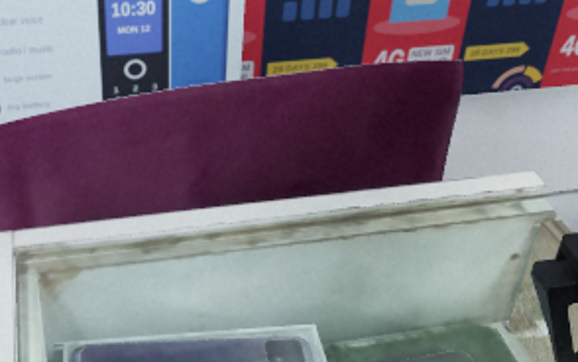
The camera's distance to point 10,85 comes out to 97.0 cm.
Point 398,65 is at a depth of 66.7 cm.
The depth at point 557,65 is 119.7 cm.
The estimated distance from point 523,32 to point 46,119 is 75.7 cm.
Measured from the camera, point 523,32 is 114.5 cm away.
Point 223,46 lies at roughly 102.3 cm from the camera.
